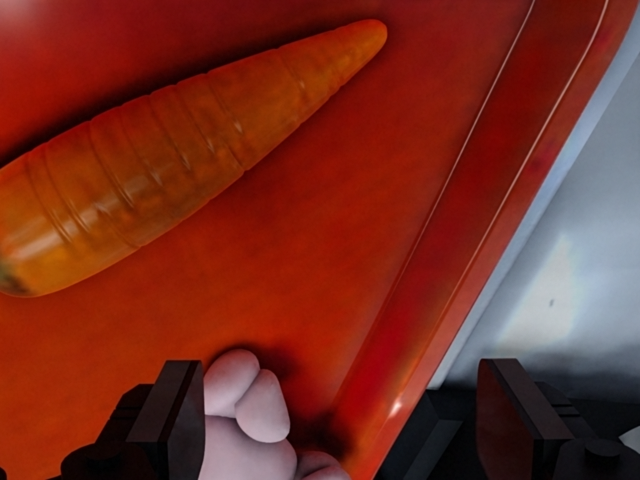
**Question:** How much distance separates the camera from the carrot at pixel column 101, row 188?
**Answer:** 0.152 m.

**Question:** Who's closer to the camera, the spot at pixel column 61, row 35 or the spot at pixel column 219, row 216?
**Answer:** The spot at pixel column 61, row 35.

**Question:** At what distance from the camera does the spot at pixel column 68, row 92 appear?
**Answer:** 0.167 m.

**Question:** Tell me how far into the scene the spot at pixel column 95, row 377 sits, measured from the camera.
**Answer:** 0.217 m.

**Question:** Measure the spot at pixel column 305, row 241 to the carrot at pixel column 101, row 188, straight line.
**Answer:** 0.069 m.

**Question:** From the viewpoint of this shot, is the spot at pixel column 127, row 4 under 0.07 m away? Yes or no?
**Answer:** No.

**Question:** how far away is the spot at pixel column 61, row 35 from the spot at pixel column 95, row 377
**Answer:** 0.101 m.

